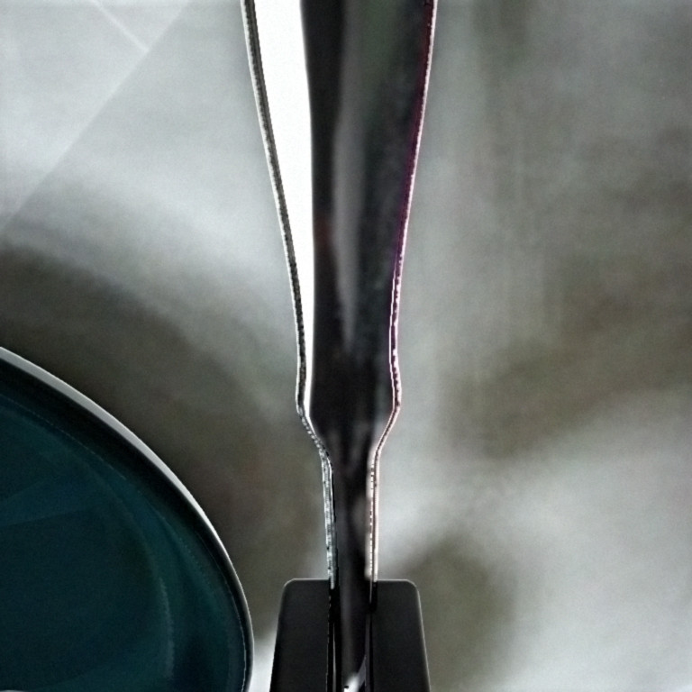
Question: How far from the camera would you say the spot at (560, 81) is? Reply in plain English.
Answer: The distance from the camera to the spot at (560, 81) comes out to 9.8cm.

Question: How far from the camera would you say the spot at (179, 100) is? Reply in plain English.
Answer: The distance from the camera to the spot at (179, 100) comes out to 10.1cm.

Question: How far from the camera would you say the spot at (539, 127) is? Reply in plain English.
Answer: The distance from the camera to the spot at (539, 127) comes out to 10.2cm.

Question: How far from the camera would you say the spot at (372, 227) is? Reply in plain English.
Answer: The distance from the camera to the spot at (372, 227) comes out to 7.4cm.

